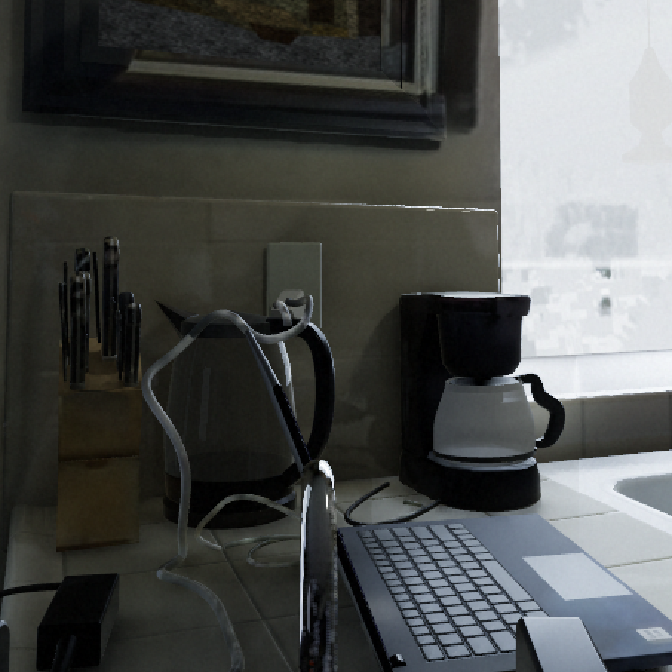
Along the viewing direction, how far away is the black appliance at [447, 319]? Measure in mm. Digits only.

1134

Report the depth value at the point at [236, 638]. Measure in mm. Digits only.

784

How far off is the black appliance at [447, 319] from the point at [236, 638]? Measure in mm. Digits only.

481

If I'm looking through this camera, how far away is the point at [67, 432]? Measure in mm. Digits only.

1009

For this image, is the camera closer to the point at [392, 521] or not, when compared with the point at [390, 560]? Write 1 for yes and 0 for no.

0

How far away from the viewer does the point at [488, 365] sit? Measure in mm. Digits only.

1120

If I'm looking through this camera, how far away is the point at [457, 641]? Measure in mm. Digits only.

723

